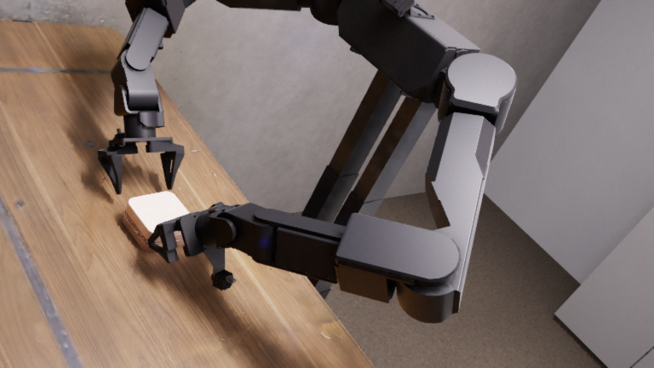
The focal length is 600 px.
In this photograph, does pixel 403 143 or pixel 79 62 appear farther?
pixel 79 62

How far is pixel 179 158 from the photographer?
3.779ft

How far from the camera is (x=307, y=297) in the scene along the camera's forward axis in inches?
44.56

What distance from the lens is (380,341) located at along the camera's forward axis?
2393mm

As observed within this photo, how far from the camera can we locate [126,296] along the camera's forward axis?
96.2 centimetres

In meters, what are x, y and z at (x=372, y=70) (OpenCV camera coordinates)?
(0.186, -0.465, 2.440)

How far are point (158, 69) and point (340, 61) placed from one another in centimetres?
74.1

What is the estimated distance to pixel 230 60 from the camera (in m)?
1.97

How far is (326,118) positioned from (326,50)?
35.2 centimetres

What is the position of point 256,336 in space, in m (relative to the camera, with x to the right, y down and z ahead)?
(-0.119, 0.258, 1.008)

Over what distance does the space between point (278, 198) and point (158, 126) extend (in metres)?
1.54

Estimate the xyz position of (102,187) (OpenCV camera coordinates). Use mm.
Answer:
(-427, 7, 1135)

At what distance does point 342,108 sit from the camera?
8.184 feet

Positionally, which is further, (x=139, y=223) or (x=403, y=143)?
(x=403, y=143)

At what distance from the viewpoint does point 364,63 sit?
7.804 ft

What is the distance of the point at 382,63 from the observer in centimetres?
111.8

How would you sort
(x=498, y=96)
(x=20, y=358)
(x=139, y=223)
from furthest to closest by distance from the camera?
1. (x=139, y=223)
2. (x=498, y=96)
3. (x=20, y=358)

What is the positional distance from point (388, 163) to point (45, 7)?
948mm

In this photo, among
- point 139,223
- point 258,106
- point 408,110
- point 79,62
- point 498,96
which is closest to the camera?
point 498,96

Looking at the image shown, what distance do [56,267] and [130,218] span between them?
155 millimetres

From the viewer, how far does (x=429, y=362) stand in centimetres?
241.4

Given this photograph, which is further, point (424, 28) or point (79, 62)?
point (79, 62)

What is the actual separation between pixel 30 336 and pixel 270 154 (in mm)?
1620
